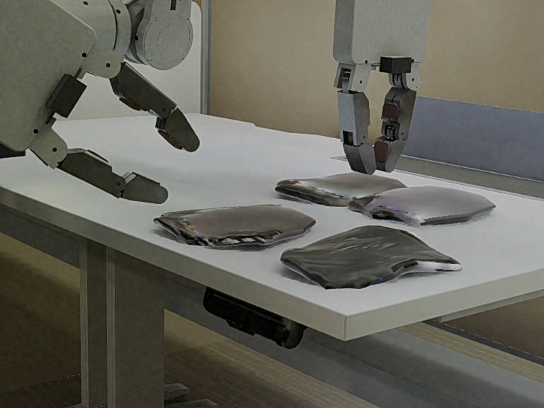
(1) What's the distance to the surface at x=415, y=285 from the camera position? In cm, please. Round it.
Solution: ~103 centimeters.
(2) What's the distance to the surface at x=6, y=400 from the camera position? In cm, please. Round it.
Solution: ~265 centimeters.
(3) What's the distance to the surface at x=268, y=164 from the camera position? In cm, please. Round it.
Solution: ~175 centimeters.
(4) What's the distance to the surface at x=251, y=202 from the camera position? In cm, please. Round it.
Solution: ~142 centimeters.
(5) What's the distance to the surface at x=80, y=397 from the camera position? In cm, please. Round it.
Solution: ~268 centimeters.
